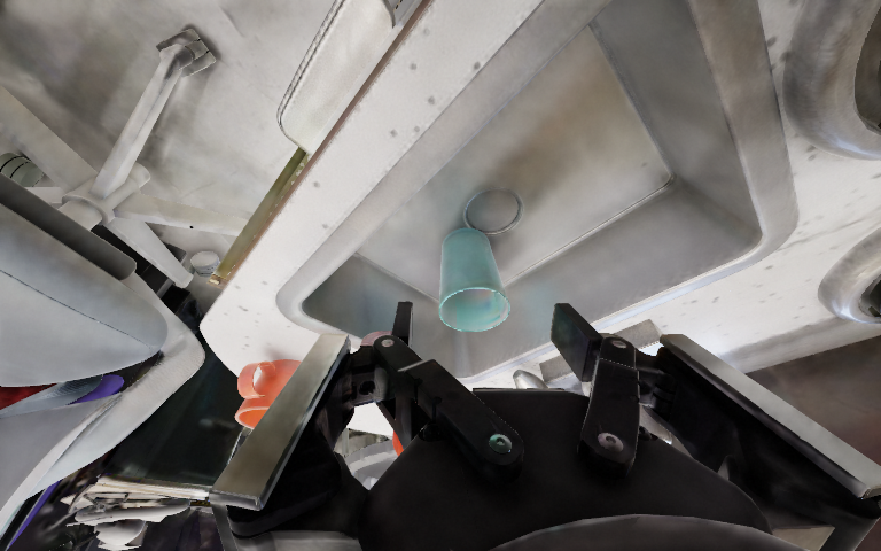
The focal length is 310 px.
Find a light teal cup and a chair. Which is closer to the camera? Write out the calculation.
Light teal cup: at (460, 304), depth ≈ 23.5 cm
Chair: at (72, 307), depth ≈ 36.1 cm
Compare the depths: 23.5 < 36.1
Closer: light teal cup
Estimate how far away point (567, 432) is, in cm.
7.8
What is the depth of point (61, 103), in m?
0.611
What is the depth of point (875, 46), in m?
0.097
